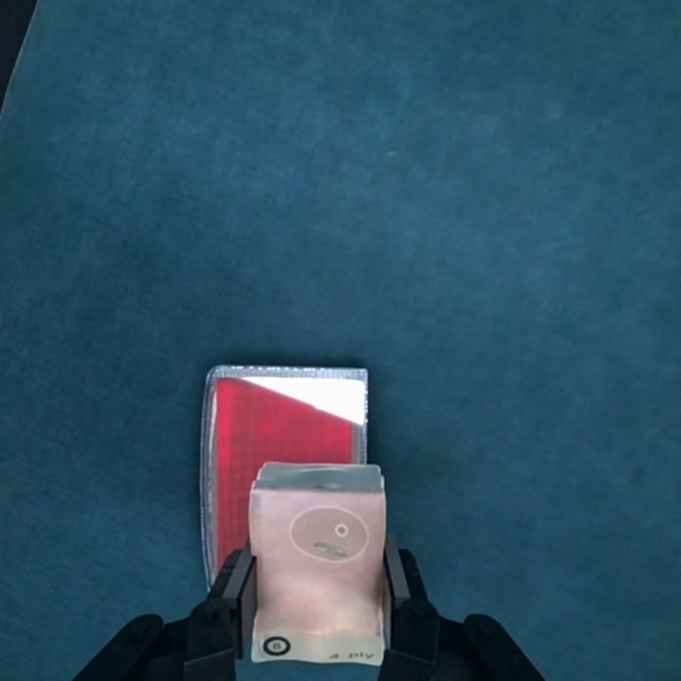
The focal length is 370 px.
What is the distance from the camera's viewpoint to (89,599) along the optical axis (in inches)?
8.21

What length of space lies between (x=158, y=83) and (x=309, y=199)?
9.7 cm

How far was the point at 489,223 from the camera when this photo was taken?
0.184 metres

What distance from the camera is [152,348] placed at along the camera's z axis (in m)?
0.196

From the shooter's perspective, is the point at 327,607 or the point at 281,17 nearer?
the point at 327,607

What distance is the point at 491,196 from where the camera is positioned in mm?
183

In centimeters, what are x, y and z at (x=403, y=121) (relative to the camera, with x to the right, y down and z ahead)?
(3.1, -10.9, 18.2)

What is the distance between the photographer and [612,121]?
0.178 m

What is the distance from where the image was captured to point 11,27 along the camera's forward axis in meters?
0.287

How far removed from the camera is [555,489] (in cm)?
19.2

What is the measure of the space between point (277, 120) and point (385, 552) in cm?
20.6

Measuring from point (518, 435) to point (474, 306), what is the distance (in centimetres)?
7.2

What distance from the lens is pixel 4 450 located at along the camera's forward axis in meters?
0.204

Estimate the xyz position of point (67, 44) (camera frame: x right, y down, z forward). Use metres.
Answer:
(-0.139, -0.151, 0.187)

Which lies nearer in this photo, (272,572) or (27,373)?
(272,572)

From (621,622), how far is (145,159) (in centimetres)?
35.1

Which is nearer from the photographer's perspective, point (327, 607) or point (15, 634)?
point (327, 607)
